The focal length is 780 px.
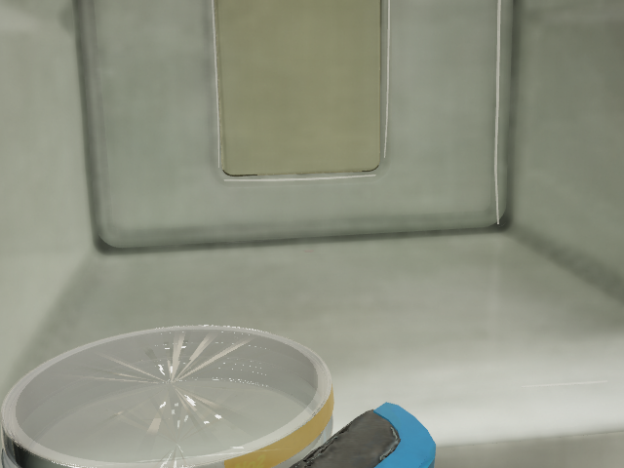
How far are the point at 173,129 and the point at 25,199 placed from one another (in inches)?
6.54

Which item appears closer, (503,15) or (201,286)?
(201,286)

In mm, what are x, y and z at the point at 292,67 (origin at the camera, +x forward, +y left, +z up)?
(465, 12, 100)

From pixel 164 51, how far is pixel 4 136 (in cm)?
18.8

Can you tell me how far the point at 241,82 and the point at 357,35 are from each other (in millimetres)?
75

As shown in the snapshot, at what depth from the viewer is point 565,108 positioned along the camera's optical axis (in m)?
0.417

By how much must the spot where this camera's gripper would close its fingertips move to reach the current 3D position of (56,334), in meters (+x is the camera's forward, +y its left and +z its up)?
(0.132, 0.067, 0.005)

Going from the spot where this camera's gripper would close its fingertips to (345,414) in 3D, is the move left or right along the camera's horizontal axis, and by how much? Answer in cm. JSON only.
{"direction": "right", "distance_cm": 5.3}

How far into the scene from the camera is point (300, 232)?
1.600ft

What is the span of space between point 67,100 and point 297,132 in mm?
137

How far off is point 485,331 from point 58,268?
7.78 inches

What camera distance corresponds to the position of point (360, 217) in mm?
493

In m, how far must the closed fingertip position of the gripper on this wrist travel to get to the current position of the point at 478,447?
0.106

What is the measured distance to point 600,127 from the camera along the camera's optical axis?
0.382 metres

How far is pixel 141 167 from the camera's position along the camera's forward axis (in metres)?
0.469

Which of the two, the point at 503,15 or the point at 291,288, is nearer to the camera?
the point at 291,288

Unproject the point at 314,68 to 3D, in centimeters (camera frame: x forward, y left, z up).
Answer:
(46.7, -0.1, 9.9)

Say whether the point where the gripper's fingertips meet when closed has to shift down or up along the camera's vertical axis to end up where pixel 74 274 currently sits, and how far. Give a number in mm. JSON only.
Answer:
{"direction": "up", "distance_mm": 27}

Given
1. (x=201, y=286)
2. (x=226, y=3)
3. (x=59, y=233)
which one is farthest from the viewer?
(x=226, y=3)

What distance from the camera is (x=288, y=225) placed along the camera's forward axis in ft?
1.599

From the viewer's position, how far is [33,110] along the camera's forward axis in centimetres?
33.2

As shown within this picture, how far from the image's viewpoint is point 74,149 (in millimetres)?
422

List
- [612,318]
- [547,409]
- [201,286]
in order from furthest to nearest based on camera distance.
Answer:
[201,286] → [612,318] → [547,409]

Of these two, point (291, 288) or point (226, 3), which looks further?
point (226, 3)

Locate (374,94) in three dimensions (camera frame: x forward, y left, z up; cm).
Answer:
(47.4, -3.8, 8.6)

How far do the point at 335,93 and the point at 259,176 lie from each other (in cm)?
6.9

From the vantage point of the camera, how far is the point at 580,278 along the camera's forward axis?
393 millimetres
